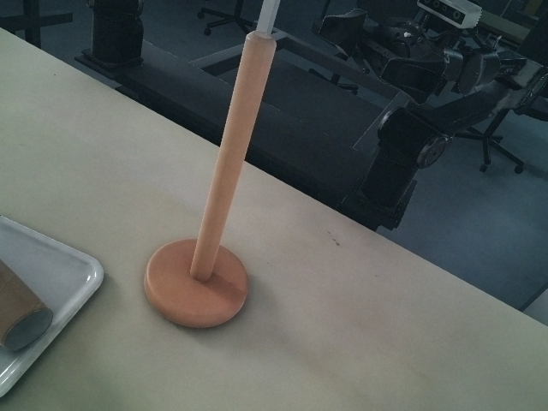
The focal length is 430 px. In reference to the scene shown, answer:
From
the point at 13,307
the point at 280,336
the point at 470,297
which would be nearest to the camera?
the point at 13,307

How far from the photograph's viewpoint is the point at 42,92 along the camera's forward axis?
77.4 centimetres

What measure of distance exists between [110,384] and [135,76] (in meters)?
0.626

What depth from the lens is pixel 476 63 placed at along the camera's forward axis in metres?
0.599

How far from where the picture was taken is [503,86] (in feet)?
2.529

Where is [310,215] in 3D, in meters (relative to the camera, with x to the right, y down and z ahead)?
(0.062, 0.017, 0.729)

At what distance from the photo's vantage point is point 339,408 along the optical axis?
0.476 metres

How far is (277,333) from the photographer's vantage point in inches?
20.79

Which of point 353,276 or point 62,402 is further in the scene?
point 353,276

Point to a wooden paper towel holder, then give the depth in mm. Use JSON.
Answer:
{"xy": [204, 281], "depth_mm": 528}

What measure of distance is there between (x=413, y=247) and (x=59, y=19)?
5.985 ft

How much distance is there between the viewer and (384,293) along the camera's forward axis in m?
0.636

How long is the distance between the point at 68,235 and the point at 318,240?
36.3 cm

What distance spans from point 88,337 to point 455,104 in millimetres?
661

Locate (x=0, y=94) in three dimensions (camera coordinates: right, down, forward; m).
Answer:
(-0.469, -0.190, 0.734)

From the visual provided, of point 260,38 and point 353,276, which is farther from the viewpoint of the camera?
point 353,276

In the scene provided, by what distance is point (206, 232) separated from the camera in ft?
1.566

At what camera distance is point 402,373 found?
1.760 ft
